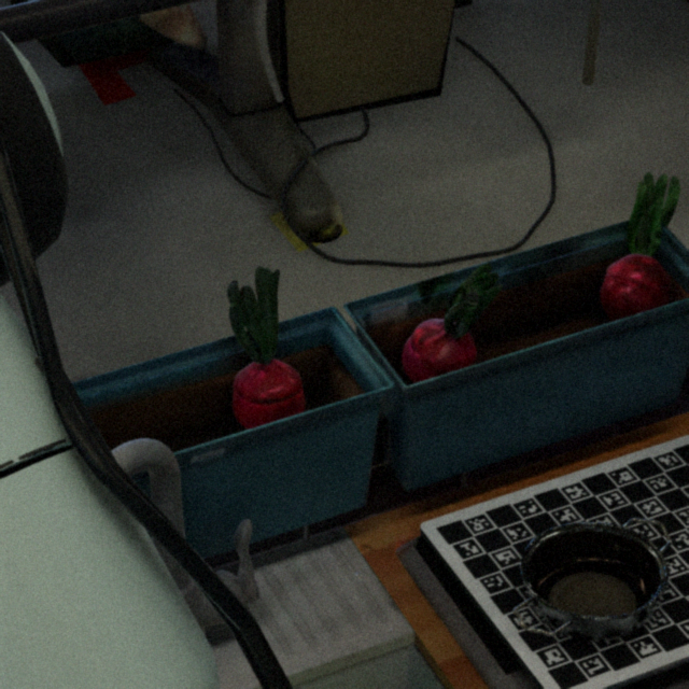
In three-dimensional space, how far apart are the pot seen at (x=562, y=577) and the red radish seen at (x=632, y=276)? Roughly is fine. around 0.2 m
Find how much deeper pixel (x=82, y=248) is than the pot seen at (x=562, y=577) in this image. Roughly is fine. around 1.3 m
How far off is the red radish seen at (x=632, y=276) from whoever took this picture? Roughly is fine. around 1.6 m
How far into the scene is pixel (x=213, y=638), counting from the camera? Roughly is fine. around 1.5 m
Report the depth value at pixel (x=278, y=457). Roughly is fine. around 1.5 m
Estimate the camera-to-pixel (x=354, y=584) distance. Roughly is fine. around 1.5 m
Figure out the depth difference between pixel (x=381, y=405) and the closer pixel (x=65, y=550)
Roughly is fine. around 1.0 m
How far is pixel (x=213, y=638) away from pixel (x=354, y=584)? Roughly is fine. around 0.1 m
